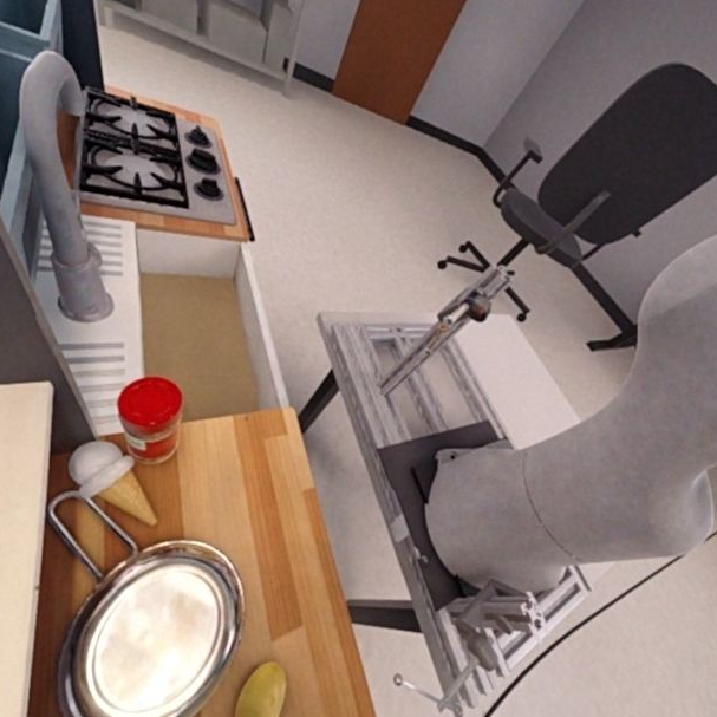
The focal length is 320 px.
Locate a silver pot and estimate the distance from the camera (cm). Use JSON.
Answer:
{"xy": [113, 662], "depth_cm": 21.6}

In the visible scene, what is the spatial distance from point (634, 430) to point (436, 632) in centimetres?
30.3

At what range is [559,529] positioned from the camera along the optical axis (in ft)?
0.89

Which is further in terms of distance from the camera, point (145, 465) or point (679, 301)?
point (145, 465)

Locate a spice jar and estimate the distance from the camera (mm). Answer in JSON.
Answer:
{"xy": [141, 448], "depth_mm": 292}

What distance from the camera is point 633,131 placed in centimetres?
111.3

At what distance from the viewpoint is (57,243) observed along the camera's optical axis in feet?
1.00

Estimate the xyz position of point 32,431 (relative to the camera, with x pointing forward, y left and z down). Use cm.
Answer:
(19.8, 19.4, 4.4)

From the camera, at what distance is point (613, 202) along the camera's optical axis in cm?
129.4

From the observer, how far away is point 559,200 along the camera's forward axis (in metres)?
1.36

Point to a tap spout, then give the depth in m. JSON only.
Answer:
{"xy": [45, 78], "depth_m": 0.239}

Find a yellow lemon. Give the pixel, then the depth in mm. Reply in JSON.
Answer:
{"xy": [262, 684], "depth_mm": 254}

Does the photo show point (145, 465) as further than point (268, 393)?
No

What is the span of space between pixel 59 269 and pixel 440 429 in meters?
0.49

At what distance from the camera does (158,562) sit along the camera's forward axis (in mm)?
251

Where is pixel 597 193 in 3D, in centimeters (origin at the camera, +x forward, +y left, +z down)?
(129.0, -97.1, -67.1)

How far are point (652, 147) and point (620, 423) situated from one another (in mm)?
1471

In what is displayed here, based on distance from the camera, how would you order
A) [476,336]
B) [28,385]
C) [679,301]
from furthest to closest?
1. [476,336]
2. [28,385]
3. [679,301]

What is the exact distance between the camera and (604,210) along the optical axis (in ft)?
4.36

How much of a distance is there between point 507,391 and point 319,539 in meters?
0.48

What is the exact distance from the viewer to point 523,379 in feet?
2.34
